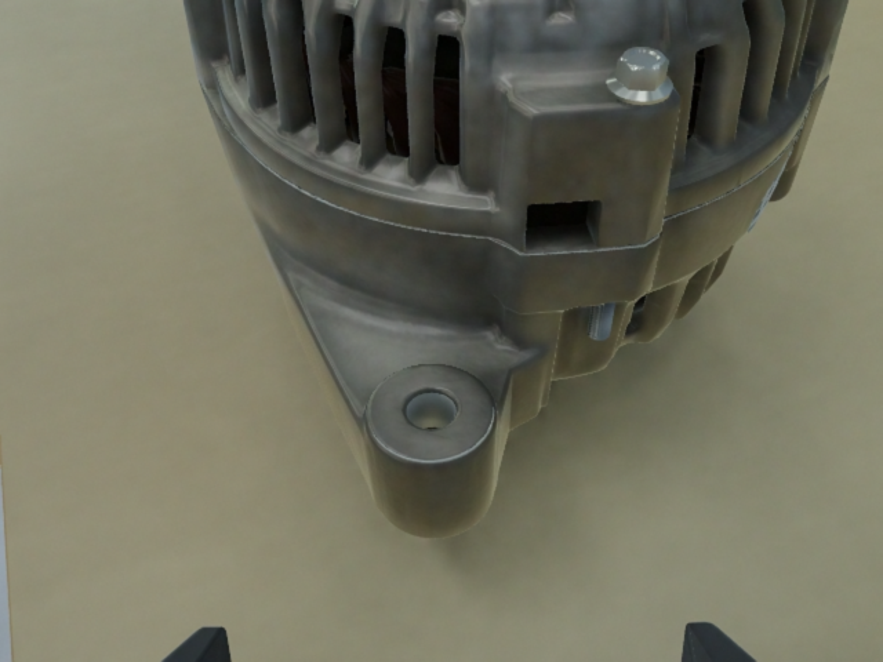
end effector proximity winner the grey alternator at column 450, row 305 vs the point at column 178, row 378 - the grey alternator
the through bolt seen at column 640, row 73 distance from viewpoint - 13.6 centimetres
the through bolt seen at column 640, row 73 side relative to gripper (left/right) - right
lateral move to align with the point at column 69, row 308 - 12.0 centimetres left
axial distance tip to the point at column 240, row 299 - 17.0 centimetres
